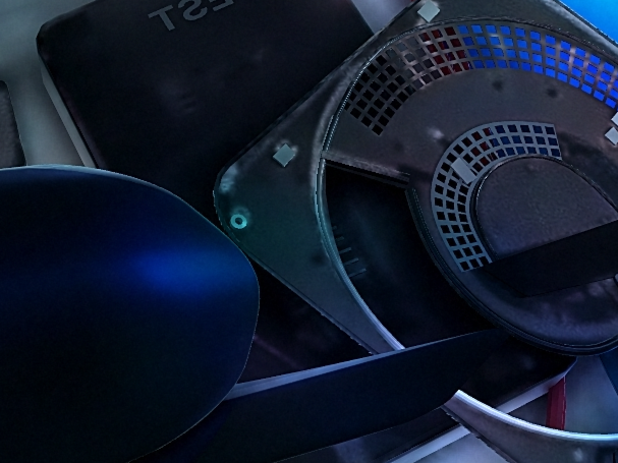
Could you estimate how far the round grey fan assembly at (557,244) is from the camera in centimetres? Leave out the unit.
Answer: 32.8
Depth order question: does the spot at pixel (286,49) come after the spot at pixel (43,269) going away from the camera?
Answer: Yes
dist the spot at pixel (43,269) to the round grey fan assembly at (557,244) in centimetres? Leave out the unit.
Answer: 19.2
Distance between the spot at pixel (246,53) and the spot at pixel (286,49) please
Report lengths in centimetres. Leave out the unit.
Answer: 1.0
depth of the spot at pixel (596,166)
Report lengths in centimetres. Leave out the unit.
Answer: 34.4
